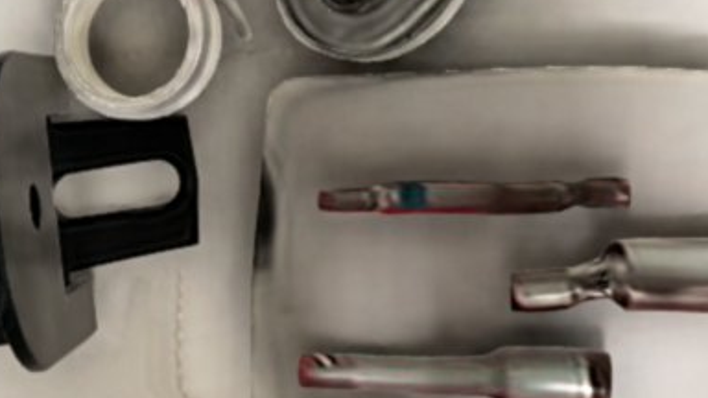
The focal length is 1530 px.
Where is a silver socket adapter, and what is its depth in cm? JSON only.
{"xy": [692, 273], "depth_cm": 23.5}
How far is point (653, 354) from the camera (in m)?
0.247
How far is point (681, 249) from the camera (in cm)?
23.8
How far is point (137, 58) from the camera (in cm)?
27.2
